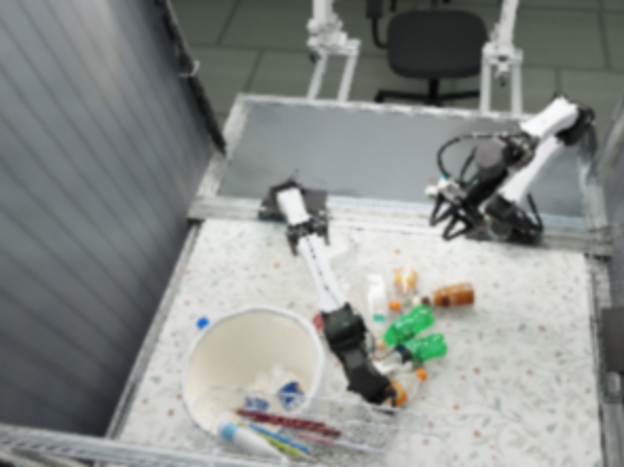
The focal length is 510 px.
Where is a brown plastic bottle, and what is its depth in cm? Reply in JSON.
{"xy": [451, 296], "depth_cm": 131.0}
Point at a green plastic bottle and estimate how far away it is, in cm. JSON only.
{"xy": [411, 330], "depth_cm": 126.4}
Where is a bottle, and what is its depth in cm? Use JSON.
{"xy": [373, 307], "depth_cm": 129.8}
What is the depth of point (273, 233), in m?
1.495
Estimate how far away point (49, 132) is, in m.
0.943
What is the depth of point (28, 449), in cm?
73.5
